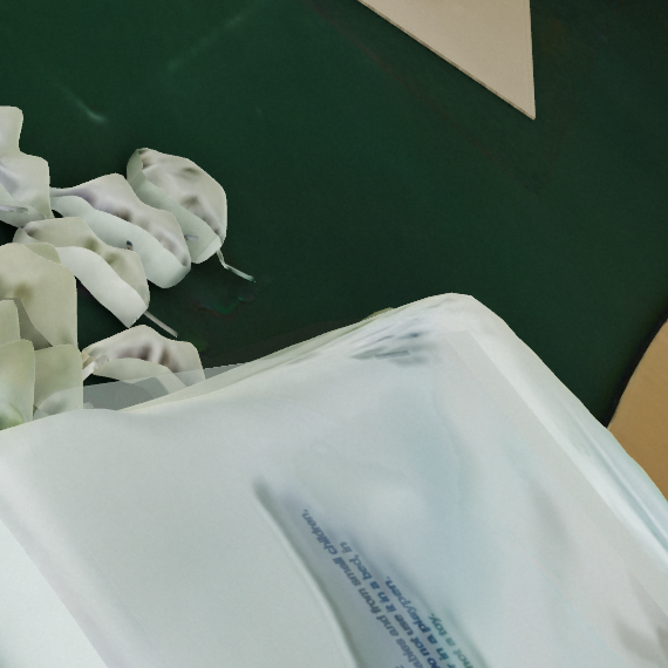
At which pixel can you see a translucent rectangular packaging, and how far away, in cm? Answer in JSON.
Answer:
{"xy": [363, 599], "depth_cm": 77.1}

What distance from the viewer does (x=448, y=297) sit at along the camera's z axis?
0.899 metres

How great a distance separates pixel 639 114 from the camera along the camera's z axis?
1.150 m

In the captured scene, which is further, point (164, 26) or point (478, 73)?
point (478, 73)

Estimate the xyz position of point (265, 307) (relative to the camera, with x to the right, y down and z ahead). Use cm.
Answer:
(-1.7, -0.7, 91.5)

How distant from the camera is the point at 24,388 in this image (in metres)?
0.787

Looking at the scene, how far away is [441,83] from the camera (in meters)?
1.071

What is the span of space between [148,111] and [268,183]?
0.039 m

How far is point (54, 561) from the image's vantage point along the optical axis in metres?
0.721

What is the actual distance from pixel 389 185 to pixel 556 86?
5.30 inches

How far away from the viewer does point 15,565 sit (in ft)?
2.365

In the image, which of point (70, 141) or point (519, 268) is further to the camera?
point (519, 268)

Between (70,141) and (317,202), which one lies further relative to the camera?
(317,202)

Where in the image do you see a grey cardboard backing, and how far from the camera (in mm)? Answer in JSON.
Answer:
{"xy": [476, 27], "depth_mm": 1110}

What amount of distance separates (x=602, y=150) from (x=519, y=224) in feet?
0.268

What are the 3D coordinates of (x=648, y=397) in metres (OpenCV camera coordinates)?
(0.087, 0.018, 1.008)

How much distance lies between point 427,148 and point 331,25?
4.7cm

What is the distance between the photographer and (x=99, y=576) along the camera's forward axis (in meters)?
0.726

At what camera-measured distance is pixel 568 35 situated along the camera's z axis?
1.156 m
